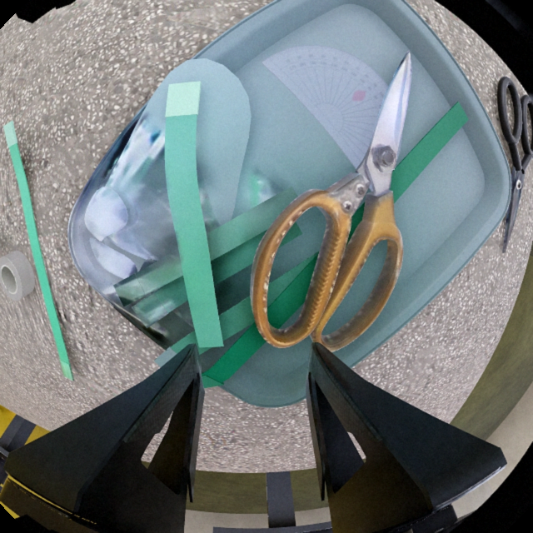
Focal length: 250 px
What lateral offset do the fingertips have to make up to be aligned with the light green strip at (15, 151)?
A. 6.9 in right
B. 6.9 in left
B. 6.9 in left
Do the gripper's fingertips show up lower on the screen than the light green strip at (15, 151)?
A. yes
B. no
A. yes
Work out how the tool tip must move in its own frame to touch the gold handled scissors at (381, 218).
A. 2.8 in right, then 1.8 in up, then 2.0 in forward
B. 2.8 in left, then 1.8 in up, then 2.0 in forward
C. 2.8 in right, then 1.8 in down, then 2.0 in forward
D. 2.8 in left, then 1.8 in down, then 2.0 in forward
A. 2.8 in right, then 1.8 in up, then 2.0 in forward
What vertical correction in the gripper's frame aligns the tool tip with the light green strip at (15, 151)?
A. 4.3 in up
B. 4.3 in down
A. 4.3 in up
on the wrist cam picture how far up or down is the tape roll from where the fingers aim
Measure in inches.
0.4 in up
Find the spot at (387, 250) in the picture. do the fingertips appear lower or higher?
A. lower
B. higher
A. lower
